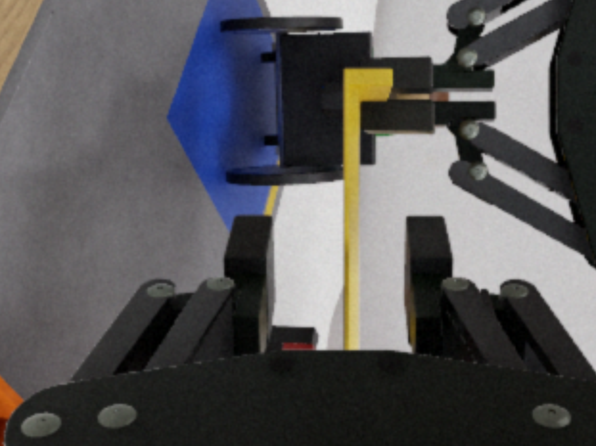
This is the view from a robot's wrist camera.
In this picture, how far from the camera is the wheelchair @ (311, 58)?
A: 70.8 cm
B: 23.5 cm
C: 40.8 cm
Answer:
C
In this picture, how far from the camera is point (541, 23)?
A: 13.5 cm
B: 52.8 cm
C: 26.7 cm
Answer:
C
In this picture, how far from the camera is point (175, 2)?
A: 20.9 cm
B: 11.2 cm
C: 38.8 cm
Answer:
C
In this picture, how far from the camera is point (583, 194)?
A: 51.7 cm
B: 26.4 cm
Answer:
B
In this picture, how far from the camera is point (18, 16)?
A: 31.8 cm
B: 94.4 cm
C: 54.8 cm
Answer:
A
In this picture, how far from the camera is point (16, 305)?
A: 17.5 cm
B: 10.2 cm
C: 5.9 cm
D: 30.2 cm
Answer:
D
